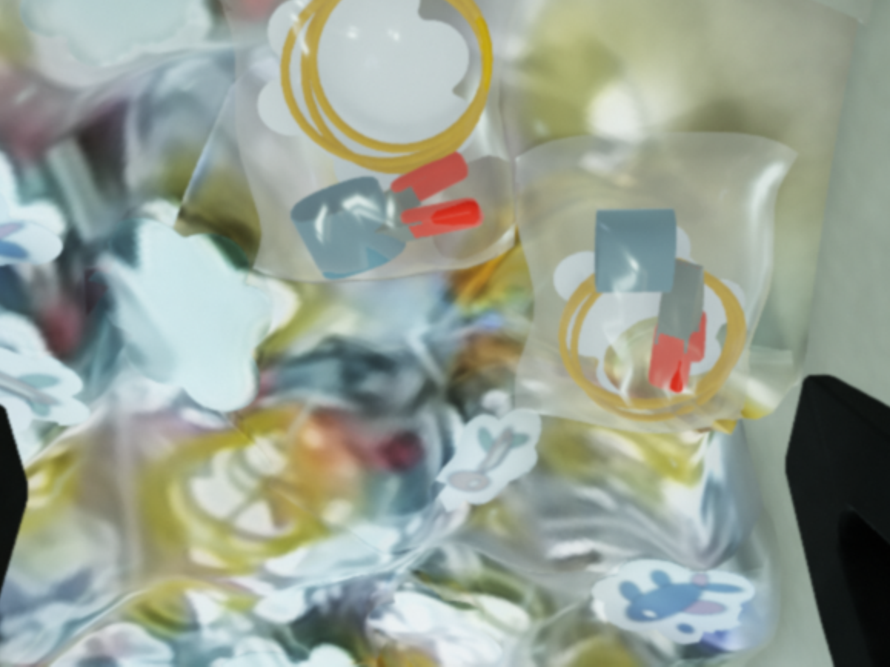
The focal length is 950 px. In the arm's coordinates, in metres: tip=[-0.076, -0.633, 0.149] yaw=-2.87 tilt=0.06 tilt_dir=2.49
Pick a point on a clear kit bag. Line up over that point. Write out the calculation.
Clear kit bag: pixel (666, 349)
Going straight down, the gripper lands at: (406, 78)
Offset right in the image ≈ 0.060 m
Offset up in the image ≈ -0.068 m
Image right, in the arm's axes = (cos(yaw), sin(yaw)) = (cos(-2.87), sin(-2.87)) = (-0.963, -0.268)
Image up, in the arm's axes = (-sin(yaw), cos(yaw)) = (0.268, -0.963)
Move = offset right × image right + offset up × image up = 0.060 × (-0.963, -0.268) + (-0.068) × (0.268, -0.963) = (-0.076, 0.049) m
Target = tip + move = (-0.076, -0.633) + (-0.076, 0.049) = (-0.152, -0.584) m
Length of the move = √((-0.076)² + 0.049²) = 0.090 m
Lined up before moving (within 0.02 m)? 0.090 ≥ 0.02, so no
